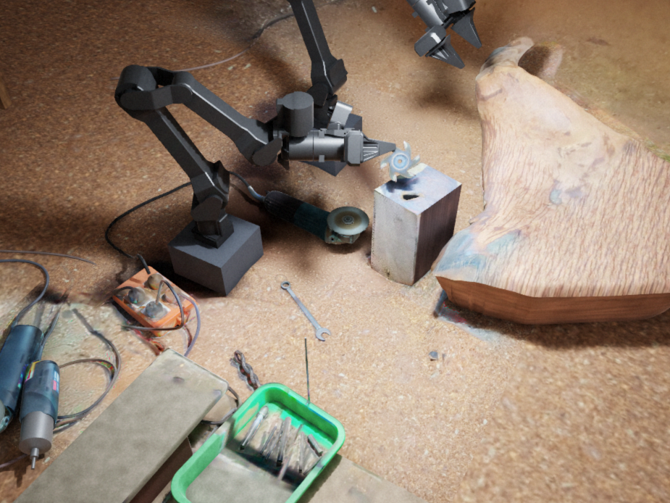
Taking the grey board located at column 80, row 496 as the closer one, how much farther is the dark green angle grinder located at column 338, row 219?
Approximately 0.5 metres.
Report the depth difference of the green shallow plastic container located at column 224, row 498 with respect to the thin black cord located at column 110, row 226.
Approximately -0.5 metres.
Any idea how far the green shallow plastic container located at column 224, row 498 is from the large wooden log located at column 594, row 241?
Approximately 0.8 metres.
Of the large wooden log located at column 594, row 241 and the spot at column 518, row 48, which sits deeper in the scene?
The spot at column 518, row 48.
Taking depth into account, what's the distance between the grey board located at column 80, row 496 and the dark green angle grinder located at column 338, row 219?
Approximately 0.8 metres.
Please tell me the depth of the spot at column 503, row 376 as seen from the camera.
Approximately 1.3 metres.
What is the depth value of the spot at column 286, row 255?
Approximately 1.6 metres.
